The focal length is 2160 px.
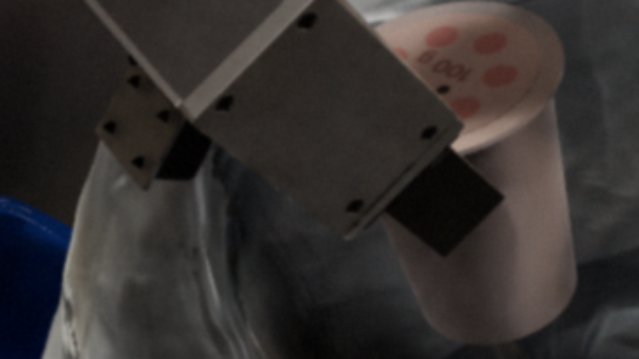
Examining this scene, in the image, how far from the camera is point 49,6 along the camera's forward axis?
2.823 ft

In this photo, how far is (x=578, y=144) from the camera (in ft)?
2.825

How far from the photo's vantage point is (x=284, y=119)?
51.4 cm

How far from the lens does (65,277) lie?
0.770 meters

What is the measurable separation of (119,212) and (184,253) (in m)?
0.027

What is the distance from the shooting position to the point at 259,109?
50.6 cm

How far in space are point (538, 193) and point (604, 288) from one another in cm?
27.0

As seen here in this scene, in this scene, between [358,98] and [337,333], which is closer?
[358,98]

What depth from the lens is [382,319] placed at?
91.6cm

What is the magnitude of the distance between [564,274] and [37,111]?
0.318 meters

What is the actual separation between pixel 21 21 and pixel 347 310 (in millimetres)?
182

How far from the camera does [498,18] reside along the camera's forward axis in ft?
2.237

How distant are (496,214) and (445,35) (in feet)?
0.201

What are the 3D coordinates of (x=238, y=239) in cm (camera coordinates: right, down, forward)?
(-3.1, 2.3, 83.0)

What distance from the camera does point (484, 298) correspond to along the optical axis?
2.249 feet

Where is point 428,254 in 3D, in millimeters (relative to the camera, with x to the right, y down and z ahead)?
(34, 24, 677)

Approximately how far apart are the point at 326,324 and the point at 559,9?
0.637ft

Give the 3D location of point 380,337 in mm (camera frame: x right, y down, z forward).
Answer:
(26, 67, 919)

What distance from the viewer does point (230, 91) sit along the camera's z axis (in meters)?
0.496
